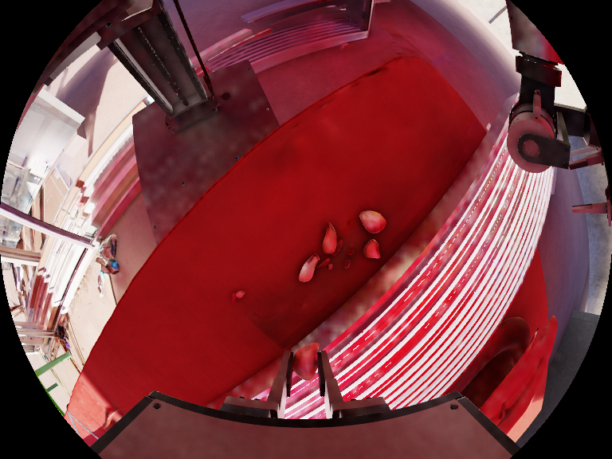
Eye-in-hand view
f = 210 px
In the real scene, the striped slab seen at (x=400, y=344) and the garlic clove seen at (x=300, y=362) are separated by 13.6cm, point to point.
The garlic clove seen at (x=300, y=362) has a depth from the camera of 14.2cm.
Between the striped slab seen at (x=400, y=344) and the point at (x=374, y=156), the one that comes first in depth is the striped slab seen at (x=400, y=344).
The distance from the camera to the point at (x=167, y=289) comes out to 21.7cm.
In camera coordinates, the point at (x=513, y=109) has a depth of 13.3cm.
The distance from the camera to the point at (x=383, y=197) comes out to 24.9cm.
